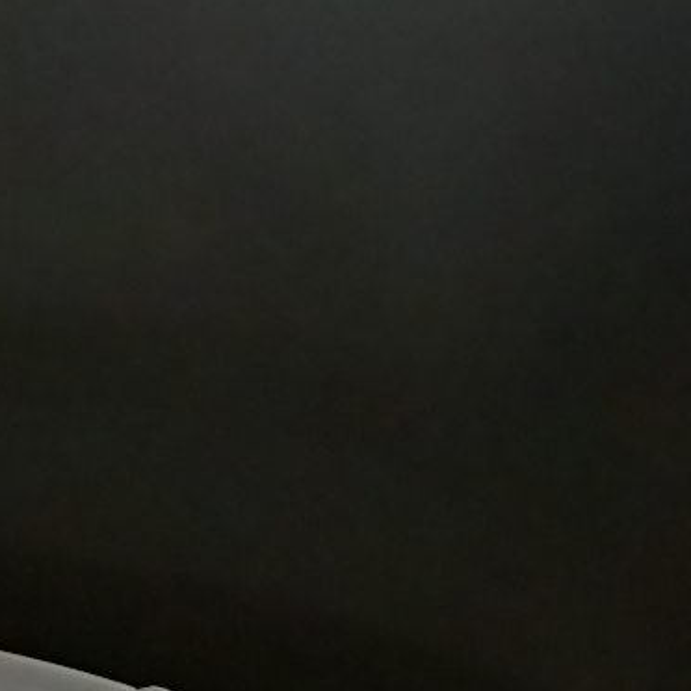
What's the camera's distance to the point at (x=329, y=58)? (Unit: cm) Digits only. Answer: 15.1
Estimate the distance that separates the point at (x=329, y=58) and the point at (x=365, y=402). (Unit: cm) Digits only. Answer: 3.7
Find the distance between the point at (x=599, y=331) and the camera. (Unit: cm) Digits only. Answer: 15.2
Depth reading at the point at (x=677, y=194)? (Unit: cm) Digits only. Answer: 14.4
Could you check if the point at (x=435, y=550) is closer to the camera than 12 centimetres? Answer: No.
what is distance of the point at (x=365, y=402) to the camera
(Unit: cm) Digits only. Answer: 16.5
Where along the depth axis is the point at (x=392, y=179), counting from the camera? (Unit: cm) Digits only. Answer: 15.4
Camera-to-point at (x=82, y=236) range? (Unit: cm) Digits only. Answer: 17.0
